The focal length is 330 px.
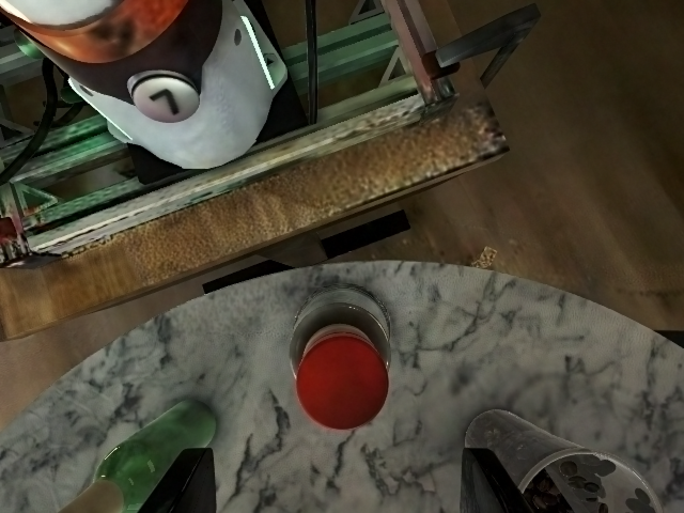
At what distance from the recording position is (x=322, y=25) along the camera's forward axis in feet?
1.27

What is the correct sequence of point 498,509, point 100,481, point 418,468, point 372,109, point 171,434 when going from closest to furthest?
point 498,509
point 100,481
point 171,434
point 418,468
point 372,109

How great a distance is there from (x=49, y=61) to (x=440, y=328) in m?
0.46

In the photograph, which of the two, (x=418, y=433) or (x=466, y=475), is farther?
(x=418, y=433)

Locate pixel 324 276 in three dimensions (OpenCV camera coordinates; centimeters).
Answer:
(-1.8, 2.0, 33.6)

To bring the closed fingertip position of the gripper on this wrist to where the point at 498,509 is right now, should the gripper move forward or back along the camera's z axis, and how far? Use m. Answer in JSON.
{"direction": "back", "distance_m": 0.026}

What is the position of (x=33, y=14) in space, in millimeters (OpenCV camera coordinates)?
(-152, -119, 163)

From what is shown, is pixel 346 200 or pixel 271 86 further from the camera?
pixel 346 200

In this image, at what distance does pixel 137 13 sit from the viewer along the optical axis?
0.553 feet

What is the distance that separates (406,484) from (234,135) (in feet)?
1.21

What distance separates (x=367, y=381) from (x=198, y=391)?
0.24 m

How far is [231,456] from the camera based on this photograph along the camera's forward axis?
0.32m

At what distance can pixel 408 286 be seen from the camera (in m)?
0.34

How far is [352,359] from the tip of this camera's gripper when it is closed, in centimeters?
6.7

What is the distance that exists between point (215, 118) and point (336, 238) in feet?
2.25

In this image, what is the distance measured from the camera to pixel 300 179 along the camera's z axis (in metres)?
0.37

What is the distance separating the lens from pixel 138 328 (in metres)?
0.33

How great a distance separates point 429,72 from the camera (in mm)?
334

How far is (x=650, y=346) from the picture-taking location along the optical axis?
0.33m

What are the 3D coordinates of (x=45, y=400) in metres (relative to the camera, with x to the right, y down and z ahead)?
(-0.292, 0.142, 0.326)

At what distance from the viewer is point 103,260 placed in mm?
366

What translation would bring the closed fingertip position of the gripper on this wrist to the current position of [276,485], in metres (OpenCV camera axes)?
(-0.061, 0.164, 0.226)

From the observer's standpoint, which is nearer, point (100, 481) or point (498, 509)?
point (498, 509)

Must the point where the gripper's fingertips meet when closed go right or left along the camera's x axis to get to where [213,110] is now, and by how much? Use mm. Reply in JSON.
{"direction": "left", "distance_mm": 104}

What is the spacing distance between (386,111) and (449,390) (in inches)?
11.35

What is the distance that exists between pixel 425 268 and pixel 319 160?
0.17 m

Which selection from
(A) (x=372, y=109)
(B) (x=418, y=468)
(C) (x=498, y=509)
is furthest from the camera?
(A) (x=372, y=109)
